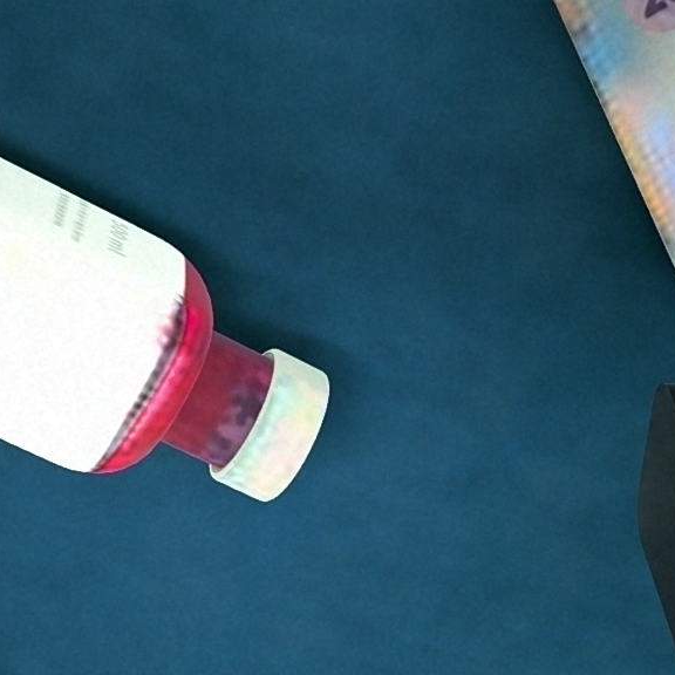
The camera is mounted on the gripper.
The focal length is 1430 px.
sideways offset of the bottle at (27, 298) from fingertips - left 2.4 in
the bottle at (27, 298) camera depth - 13.7 in
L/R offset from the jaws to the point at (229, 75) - left 0.5 in
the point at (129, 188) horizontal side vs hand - left
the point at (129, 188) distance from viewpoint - 15.5 in
